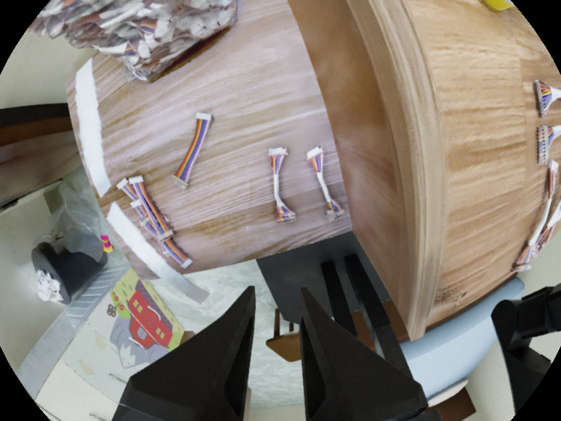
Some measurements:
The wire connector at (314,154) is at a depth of 259mm.
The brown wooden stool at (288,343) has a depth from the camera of 967mm.
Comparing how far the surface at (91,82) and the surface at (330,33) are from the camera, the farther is the surface at (91,82).
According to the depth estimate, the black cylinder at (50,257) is 647mm from the camera.
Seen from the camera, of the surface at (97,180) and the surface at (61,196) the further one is the surface at (61,196).
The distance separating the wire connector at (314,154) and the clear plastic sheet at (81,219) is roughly 1508mm.
